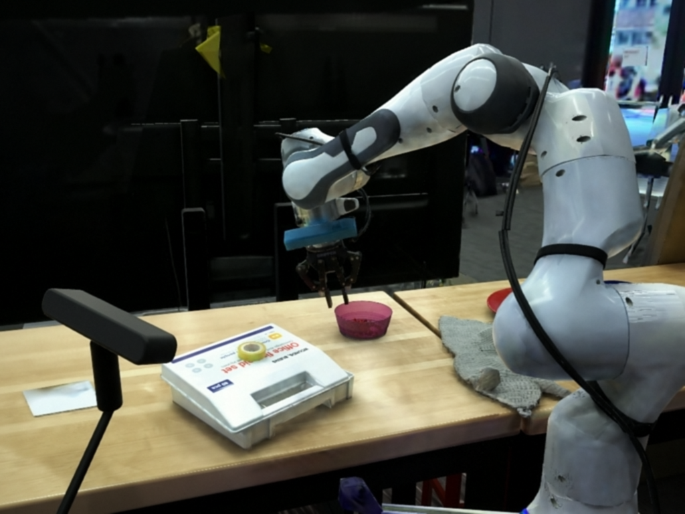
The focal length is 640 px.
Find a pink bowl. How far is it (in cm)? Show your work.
Location: (362, 332)
Opposite edges: (336, 320), (389, 320)
Span in pixels = 389 - 336 = 53 px
Physical span ≈ 10.7 cm
Depth = focal length × physical span / span in pixels = 640 × 10.7 / 53 = 129.2 cm
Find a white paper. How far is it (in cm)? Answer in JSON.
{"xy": [71, 399], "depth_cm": 103.6}
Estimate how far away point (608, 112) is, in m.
0.750
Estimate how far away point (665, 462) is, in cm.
233.6
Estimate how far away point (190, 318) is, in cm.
137.9
